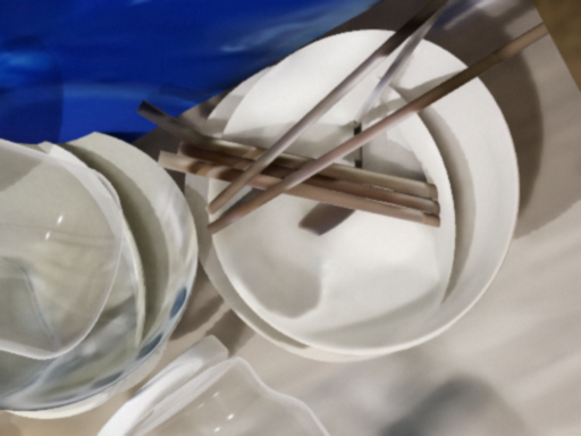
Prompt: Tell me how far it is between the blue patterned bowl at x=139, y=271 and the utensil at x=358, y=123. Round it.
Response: ~15 cm.

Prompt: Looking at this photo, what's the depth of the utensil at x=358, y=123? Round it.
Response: ~88 cm.

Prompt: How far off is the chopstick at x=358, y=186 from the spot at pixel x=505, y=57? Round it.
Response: ~12 cm.

